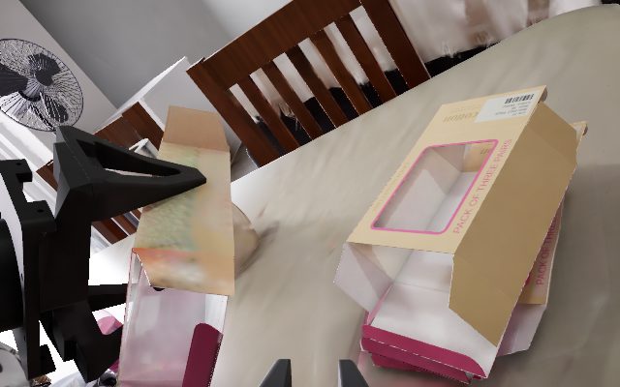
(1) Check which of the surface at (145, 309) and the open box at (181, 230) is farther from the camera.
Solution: The surface at (145, 309) is the farther one.
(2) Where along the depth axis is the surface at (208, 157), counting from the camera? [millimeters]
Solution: I'd estimate 301 mm.
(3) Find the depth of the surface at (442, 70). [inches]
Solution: The depth is 58.7 in.
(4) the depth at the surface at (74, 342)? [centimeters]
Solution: Approximately 26.5 cm.
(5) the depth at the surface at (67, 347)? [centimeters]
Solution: It's about 26.4 cm away.
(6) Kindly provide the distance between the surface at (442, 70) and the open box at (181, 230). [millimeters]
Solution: Best guess: 1432 mm.
